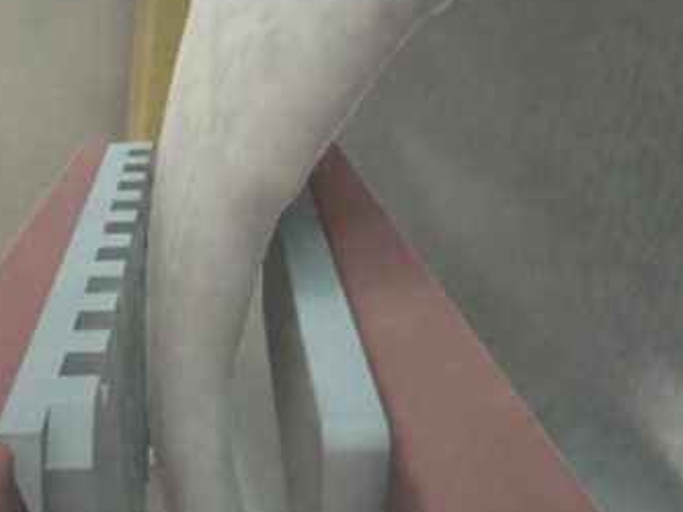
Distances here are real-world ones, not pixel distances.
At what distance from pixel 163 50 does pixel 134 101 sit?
0.077ft

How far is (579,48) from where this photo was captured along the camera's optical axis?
9.1 cm

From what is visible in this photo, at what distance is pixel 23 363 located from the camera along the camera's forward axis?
35mm

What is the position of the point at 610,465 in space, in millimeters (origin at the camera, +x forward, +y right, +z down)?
(96, 31, 24)

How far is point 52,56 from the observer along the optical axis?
247 mm

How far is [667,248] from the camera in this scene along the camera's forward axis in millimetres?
87

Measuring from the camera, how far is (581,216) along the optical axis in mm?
96

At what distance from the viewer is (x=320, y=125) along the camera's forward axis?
0.037m

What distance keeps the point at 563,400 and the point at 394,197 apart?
0.136ft

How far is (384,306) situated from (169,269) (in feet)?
0.042

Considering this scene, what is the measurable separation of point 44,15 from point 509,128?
19.4 centimetres

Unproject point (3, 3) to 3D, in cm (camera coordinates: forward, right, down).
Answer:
(22.6, -11.2, -8.4)

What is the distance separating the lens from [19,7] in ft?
0.756

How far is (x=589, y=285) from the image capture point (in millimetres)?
96

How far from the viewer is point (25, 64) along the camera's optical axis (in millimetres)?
242

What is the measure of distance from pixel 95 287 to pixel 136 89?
7.87 inches

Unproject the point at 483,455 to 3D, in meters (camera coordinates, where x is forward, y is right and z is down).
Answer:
(0.032, 0.006, 0.008)

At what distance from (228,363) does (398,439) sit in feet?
0.051
